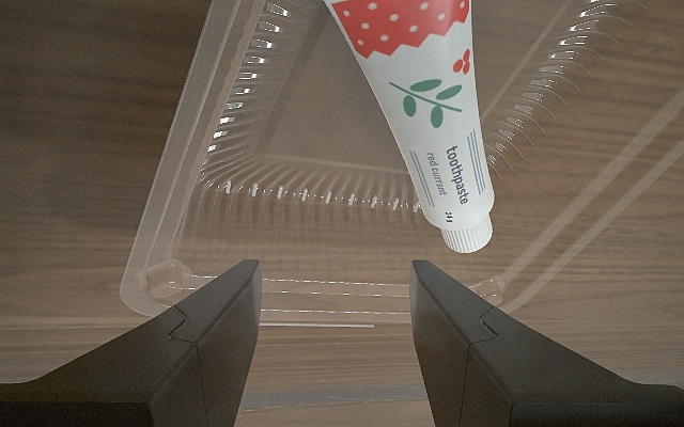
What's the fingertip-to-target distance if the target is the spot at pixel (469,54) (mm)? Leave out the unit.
65
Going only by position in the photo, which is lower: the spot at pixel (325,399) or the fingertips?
the spot at pixel (325,399)
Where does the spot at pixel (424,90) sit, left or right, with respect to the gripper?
right
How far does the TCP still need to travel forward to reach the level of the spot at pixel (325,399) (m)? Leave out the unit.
0.132
